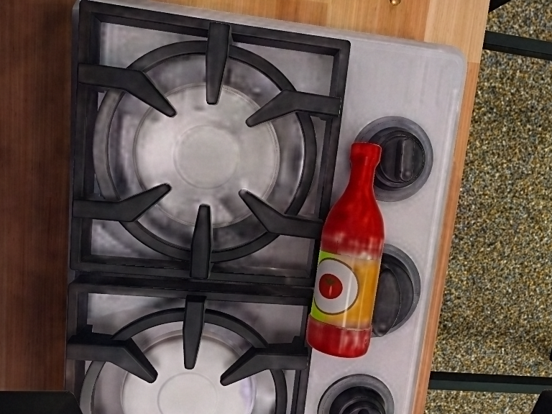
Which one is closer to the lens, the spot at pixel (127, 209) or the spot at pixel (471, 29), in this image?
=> The spot at pixel (127, 209)
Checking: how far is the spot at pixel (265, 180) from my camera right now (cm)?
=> 21.2 cm
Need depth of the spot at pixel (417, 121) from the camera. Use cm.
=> 22.0 cm
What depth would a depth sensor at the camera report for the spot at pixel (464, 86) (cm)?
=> 23.1 cm
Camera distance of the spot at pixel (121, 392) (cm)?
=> 22.8 cm
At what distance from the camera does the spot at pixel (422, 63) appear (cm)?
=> 21.6 cm
